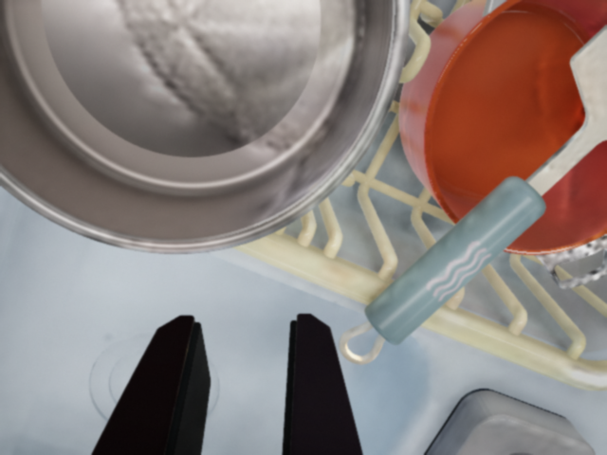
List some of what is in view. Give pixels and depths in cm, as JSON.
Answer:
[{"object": "spatula", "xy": [473, 230], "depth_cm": 15.4}, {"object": "yellow drying rack", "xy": [275, 250], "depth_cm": 16.1}]

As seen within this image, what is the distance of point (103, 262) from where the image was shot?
0.755ft

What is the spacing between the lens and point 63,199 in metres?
0.127

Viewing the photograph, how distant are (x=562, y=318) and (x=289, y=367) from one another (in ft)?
0.422

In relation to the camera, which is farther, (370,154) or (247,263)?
(370,154)

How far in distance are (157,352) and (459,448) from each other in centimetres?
11.9

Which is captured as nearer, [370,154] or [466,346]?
[466,346]

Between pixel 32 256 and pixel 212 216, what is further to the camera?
pixel 32 256

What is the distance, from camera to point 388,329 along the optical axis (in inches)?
6.22

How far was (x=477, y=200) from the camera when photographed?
223 mm

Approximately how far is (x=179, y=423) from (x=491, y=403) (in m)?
0.123

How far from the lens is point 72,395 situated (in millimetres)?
253

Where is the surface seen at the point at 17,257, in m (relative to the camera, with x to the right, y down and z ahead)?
(-0.116, 0.012, 0.224)

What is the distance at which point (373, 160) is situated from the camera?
0.218m

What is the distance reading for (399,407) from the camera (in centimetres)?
21.5

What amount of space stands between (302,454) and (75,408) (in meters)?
0.196

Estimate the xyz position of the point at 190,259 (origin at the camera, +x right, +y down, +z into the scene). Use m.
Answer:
(-0.048, 0.013, 0.233)

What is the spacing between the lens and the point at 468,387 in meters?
0.195
